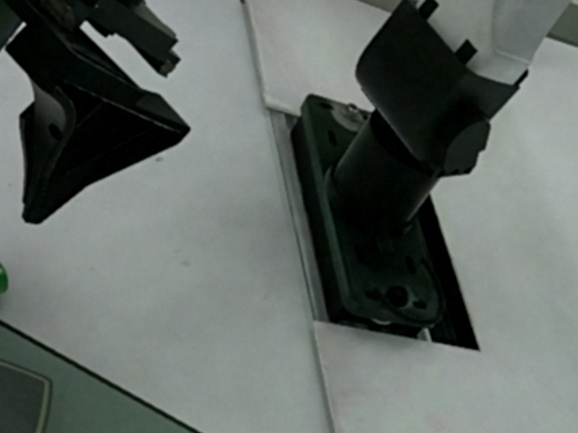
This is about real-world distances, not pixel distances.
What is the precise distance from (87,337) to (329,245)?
0.601 feet

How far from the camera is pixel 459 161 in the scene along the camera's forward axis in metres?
0.636

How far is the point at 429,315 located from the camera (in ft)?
2.167

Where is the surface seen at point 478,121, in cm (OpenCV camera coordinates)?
(11.1, -5.5, 60.9)

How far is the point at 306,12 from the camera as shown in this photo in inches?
35.56

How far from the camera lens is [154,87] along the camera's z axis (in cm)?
74.7

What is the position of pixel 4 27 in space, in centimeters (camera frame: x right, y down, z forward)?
(-12.0, -7.9, 47.0)

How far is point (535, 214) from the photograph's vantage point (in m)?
0.851

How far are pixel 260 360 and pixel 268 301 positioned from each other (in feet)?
0.165

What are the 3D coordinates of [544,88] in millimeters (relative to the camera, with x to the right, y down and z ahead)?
(251, -125, 1022)

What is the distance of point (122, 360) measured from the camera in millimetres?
565

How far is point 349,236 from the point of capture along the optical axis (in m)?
0.680

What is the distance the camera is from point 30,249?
0.592m

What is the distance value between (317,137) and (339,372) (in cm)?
19.2

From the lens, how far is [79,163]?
1.422 ft
